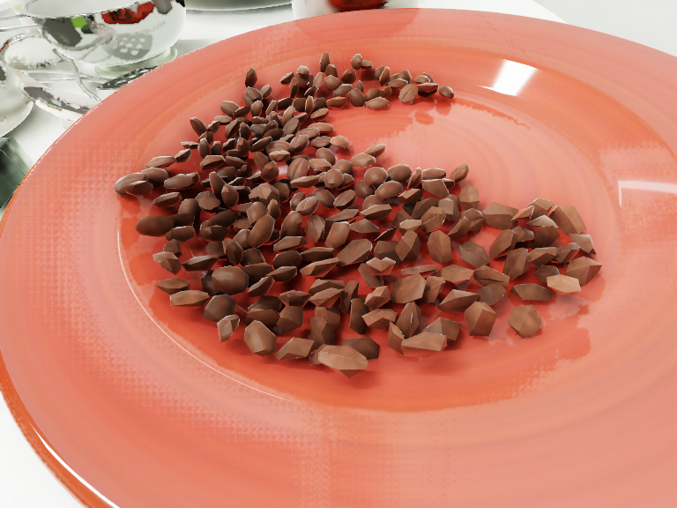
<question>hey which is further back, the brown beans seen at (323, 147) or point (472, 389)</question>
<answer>The brown beans seen at (323, 147).</answer>
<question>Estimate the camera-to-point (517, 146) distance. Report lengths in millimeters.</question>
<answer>150mm.</answer>
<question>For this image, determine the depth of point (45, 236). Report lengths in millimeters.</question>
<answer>108mm.</answer>
